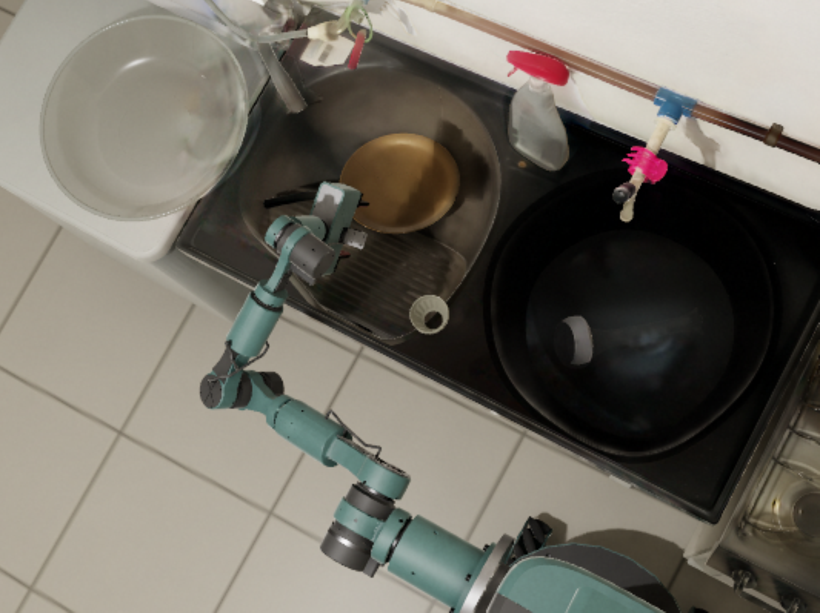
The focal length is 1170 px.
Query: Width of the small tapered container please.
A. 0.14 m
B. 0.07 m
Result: B
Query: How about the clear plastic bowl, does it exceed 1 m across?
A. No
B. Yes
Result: A
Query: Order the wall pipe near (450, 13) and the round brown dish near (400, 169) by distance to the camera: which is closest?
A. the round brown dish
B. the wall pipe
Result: B
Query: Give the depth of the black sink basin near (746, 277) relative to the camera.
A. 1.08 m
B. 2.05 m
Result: B
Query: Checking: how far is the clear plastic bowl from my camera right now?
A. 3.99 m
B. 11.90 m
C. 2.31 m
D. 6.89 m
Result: C
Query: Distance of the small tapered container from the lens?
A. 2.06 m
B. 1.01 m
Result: A
